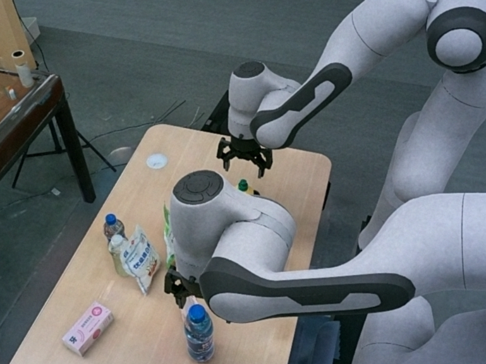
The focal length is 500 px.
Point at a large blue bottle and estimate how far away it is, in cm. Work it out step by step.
Position in the image: (200, 344)
Endpoints: (186, 338), (212, 335)
Size in the image = √((212 - 186)² + (338 - 335)²) = 26 px
Real size ≈ 6.5 cm
Distance from the camera = focal length × real size / size in the image = 500 × 6.5 / 26 = 125.0 cm
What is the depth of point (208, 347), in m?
1.260
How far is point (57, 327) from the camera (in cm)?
139.3
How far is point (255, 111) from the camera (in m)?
1.168
